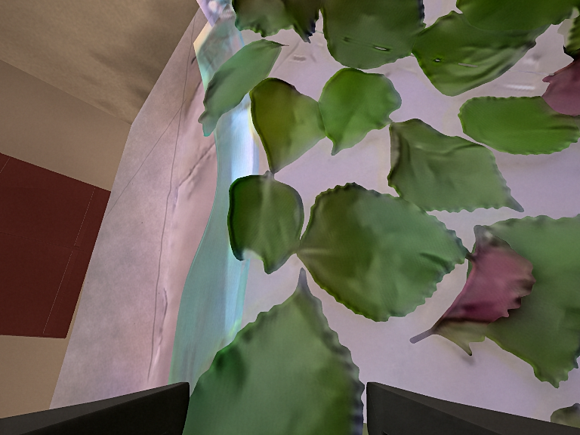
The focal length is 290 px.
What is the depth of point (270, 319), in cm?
9.4
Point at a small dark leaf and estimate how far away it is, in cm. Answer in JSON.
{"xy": [260, 206], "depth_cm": 16.1}
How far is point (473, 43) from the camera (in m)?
0.201
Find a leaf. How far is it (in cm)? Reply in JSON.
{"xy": [517, 279], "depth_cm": 12.7}
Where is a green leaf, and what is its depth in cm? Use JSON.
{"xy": [450, 165], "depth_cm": 17.2}
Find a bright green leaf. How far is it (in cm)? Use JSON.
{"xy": [351, 94], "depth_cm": 21.8}
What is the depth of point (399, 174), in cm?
17.1
